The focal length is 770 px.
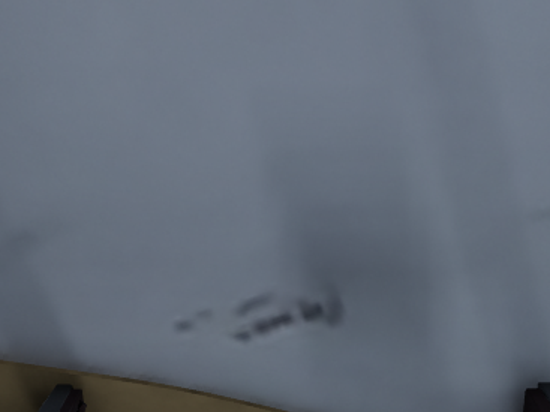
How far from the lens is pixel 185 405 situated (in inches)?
6.48

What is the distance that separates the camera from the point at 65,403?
0.157 m

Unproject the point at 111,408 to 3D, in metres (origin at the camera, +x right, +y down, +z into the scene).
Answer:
(-0.035, 0.044, 0.165)

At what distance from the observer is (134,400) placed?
16.5 centimetres

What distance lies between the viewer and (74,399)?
159mm

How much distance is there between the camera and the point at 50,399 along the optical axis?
6.20 inches

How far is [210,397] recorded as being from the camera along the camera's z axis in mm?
164

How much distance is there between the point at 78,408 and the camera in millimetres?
160

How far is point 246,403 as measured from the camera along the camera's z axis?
0.539 feet

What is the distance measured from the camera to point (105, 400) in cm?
16.5
